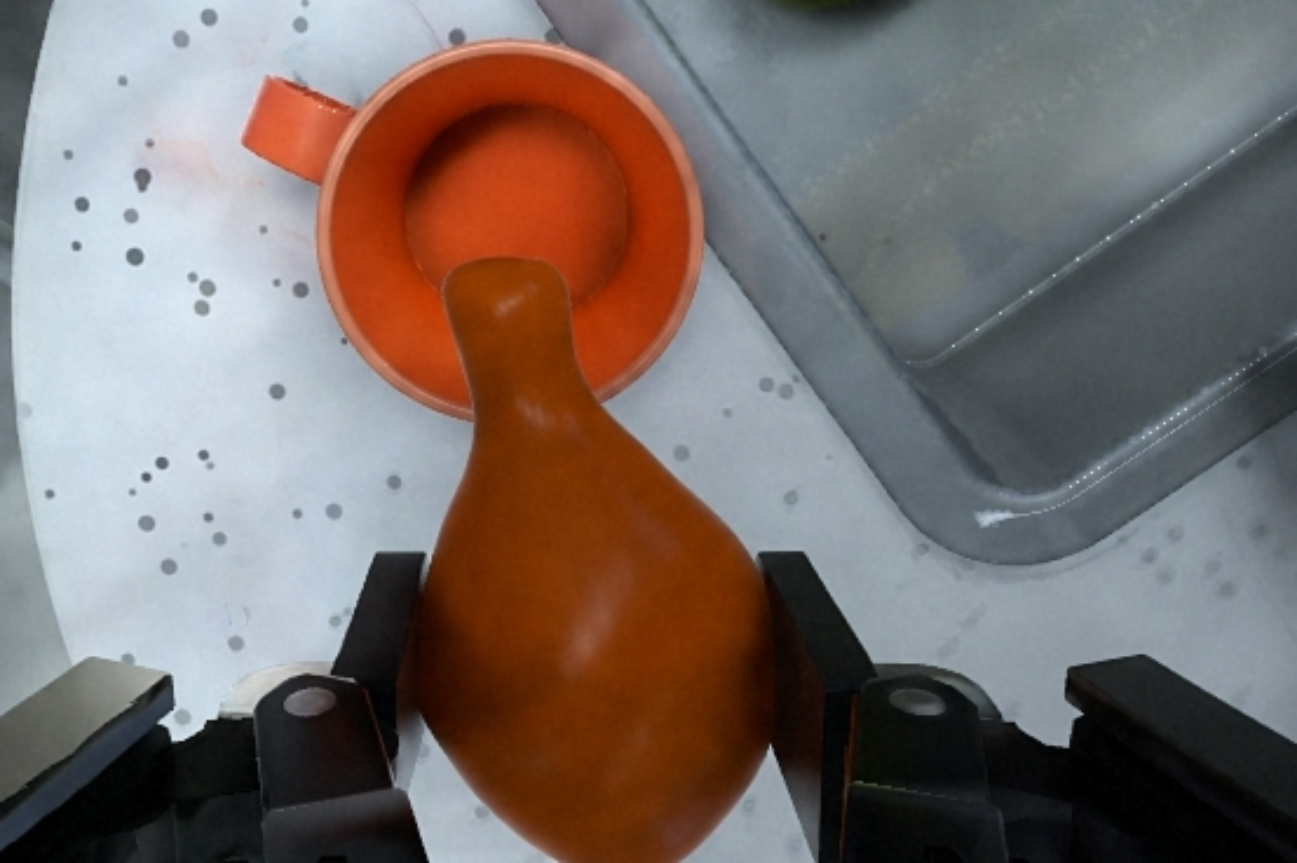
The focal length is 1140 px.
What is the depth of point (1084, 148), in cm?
27.4
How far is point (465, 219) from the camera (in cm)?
20.8
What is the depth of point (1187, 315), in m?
0.235
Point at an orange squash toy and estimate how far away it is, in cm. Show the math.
Position in the image: (643, 688)
Edge pixels: (432, 555), (757, 566)
Span in pixels = sqrt((757 - 432)^2 + (566 - 555)^2) = 325 px
True span: about 4.0 cm
Distance = focal length * true span / span in pixels = 1140 * 4.0 / 325 = 14.0 cm
